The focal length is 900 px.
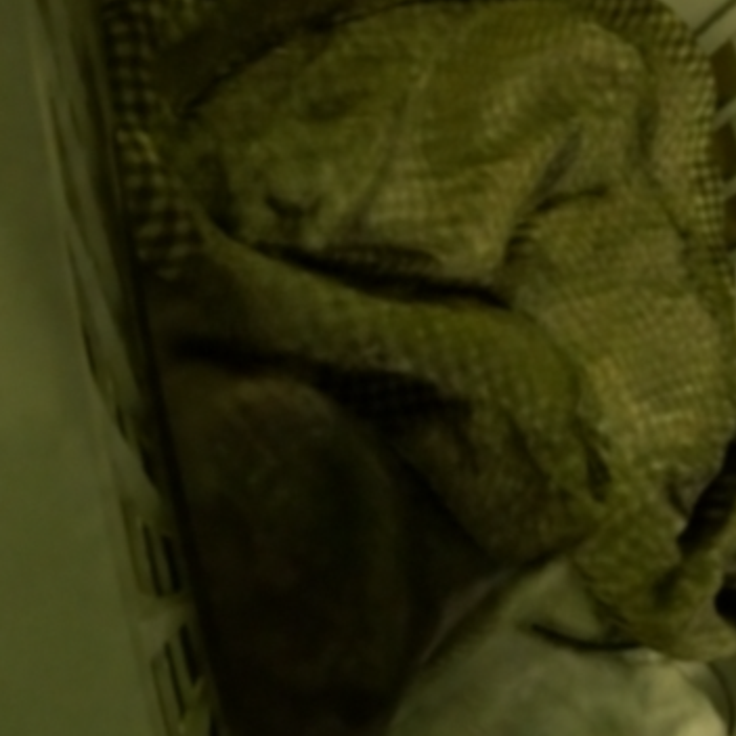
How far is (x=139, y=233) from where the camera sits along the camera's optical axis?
0.929ft

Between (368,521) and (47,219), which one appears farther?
(368,521)

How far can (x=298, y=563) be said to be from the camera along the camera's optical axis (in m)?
0.273

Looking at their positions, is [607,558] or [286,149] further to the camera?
[607,558]

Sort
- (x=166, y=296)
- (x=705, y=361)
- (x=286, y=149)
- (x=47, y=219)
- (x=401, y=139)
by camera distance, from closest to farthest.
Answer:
(x=47, y=219), (x=166, y=296), (x=286, y=149), (x=401, y=139), (x=705, y=361)

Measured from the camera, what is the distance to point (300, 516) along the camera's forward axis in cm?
28.0

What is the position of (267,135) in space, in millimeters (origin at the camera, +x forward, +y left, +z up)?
(311, 32, 75)

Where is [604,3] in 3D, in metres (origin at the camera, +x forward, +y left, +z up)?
(0.394, -0.101, 0.153)

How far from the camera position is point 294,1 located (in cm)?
33.3

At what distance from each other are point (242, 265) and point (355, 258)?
5.5 centimetres

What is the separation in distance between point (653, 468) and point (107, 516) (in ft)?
0.940

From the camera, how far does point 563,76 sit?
38.6 cm

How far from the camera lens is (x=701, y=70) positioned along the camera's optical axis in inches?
16.36

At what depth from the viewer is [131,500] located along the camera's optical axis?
0.678 feet

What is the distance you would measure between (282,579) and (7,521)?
0.557ft

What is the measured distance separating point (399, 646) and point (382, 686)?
2.0 centimetres

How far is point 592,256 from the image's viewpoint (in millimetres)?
374
